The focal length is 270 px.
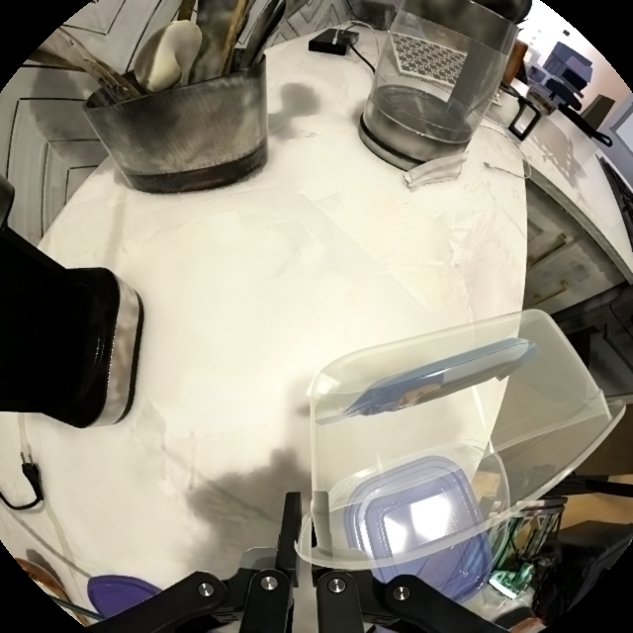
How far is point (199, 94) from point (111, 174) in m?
0.244

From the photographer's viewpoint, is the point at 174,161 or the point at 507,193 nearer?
the point at 174,161

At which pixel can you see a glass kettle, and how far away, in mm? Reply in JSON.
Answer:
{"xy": [442, 82], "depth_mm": 170}

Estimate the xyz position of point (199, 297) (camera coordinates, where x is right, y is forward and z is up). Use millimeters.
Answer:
(-109, 231, 18)

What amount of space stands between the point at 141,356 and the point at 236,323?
10.0 centimetres

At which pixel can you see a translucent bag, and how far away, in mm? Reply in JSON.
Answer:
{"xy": [447, 171], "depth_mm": 286}

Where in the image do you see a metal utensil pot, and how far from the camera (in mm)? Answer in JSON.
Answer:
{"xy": [197, 155], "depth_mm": 211}

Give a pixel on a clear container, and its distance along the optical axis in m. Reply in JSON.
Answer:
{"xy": [385, 449], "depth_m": 0.064}

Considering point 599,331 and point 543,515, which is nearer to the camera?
point 543,515

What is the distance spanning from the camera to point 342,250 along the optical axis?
0.254 meters

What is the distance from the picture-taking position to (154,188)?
0.249 meters

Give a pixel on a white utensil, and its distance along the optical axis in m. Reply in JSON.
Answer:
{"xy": [165, 67], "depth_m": 0.126}

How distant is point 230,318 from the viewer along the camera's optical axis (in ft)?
0.746

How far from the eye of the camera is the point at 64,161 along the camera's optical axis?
0.213 m

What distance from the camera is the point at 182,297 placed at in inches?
9.04

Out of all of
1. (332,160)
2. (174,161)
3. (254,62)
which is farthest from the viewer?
(332,160)

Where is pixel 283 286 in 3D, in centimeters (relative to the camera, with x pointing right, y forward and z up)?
(-3.0, 23.9, 2.7)

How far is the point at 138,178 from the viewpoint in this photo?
23.2 centimetres

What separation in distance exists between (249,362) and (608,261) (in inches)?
34.16

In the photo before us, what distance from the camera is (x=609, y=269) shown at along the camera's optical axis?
0.400 meters

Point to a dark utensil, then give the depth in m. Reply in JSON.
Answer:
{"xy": [253, 38], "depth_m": 0.144}

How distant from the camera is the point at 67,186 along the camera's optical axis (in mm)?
242

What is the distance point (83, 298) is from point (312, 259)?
219 millimetres
